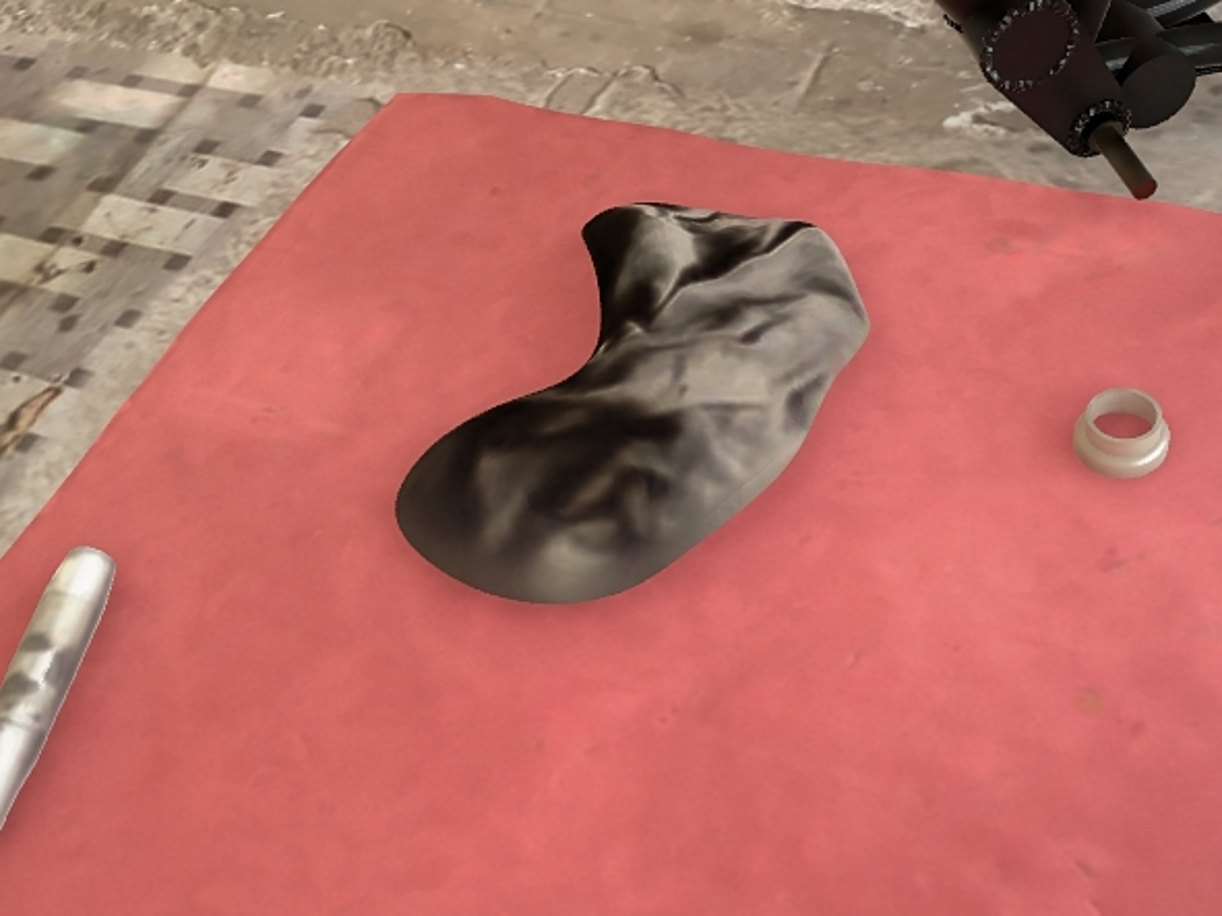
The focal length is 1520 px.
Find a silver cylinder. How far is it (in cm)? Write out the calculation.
Location: (13, 730)
Endpoints: (2, 682), (59, 708)
Span in the image = sqrt((59 - 2)^2 + (708 - 682)^2) = 63 px
Real span ≈ 2.5 cm
Distance = focal length * real span / span in the image = 1520 * 2.5 / 63 = 60.3 cm
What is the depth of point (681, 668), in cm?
60.2
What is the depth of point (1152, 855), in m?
0.524
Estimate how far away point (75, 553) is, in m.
0.660
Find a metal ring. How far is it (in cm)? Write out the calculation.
Location: (1148, 449)
Endpoints: (1073, 433), (1169, 433)
Span in the image = 1169 - 1073 = 96 px
Real span ≈ 3.8 cm
Distance = focal length * real span / span in the image = 1520 * 3.8 / 96 = 60.2 cm
